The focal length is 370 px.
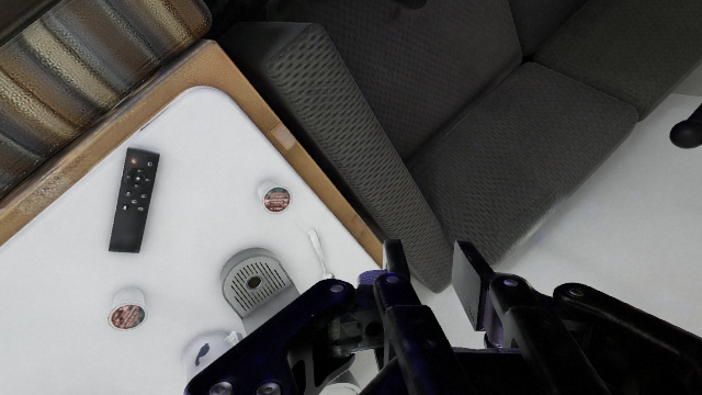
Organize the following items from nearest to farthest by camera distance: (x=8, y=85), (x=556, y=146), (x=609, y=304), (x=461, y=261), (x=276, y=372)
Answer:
(x=276, y=372) < (x=609, y=304) < (x=461, y=261) < (x=8, y=85) < (x=556, y=146)

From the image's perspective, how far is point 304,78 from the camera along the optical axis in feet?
2.060

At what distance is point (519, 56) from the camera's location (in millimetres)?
1098

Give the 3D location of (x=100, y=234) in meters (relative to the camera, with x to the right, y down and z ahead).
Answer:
(-0.347, 0.051, 0.516)

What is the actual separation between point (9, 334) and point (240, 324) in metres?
0.321

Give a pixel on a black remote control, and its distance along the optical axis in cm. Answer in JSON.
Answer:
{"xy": [136, 210], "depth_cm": 51.2}

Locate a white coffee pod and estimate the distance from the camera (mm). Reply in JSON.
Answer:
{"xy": [131, 304], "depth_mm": 527}

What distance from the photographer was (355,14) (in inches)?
32.00

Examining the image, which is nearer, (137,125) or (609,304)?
(609,304)

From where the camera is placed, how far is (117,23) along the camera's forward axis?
48.3 centimetres

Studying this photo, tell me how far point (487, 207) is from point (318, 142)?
46.1 centimetres

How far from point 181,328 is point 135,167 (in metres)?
0.297

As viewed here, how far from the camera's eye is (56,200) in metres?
0.493

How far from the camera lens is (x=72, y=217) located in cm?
49.3

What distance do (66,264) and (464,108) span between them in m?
0.972

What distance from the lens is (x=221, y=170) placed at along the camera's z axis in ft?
1.844

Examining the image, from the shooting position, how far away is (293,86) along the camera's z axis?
62.6cm

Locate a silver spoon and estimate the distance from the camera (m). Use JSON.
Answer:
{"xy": [314, 230], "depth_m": 0.682}

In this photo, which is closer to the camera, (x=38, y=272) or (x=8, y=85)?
(x=8, y=85)

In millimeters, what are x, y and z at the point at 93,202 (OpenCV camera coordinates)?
(-344, 7, 498)
